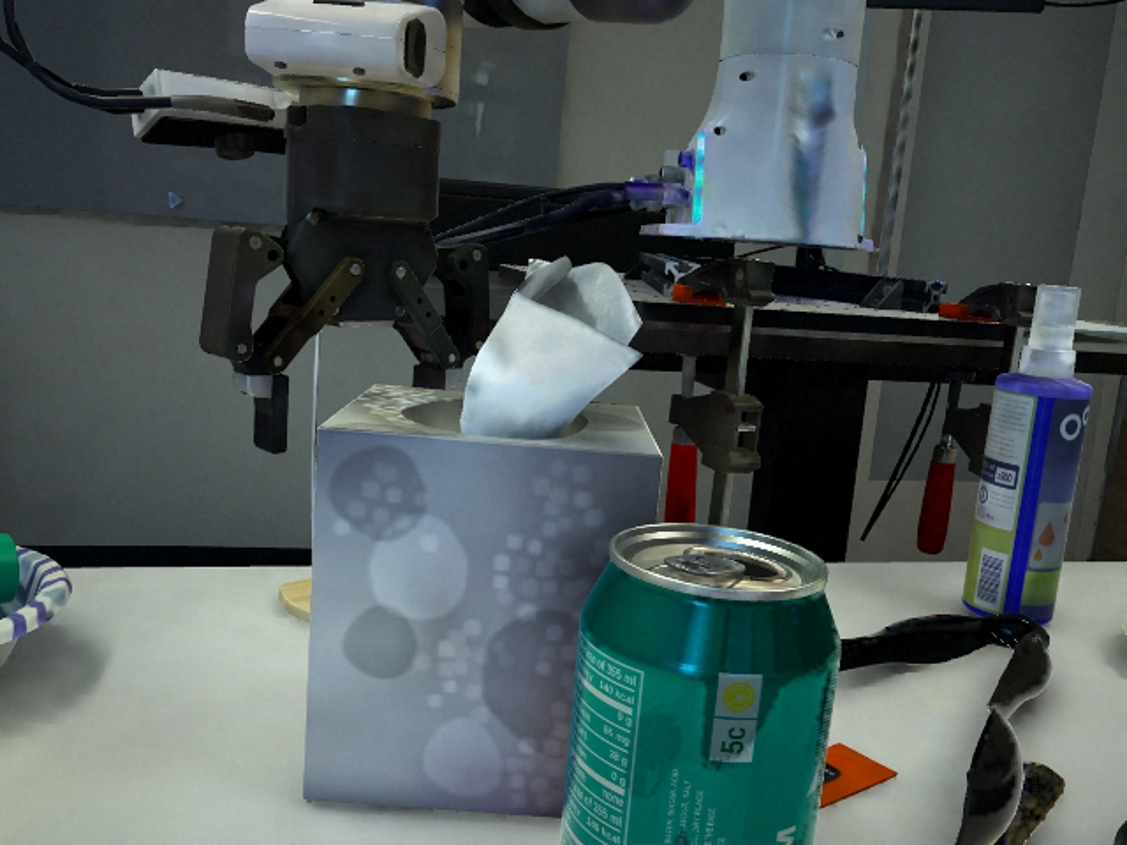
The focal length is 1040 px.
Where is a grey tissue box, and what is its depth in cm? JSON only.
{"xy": [453, 604], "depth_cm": 34.4}
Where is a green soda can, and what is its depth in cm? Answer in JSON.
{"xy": [707, 618], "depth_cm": 23.4}
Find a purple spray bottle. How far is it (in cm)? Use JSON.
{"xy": [1038, 442], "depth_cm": 57.1}
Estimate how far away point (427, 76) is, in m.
0.46
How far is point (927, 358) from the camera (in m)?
0.70
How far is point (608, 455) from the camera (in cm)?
33.6
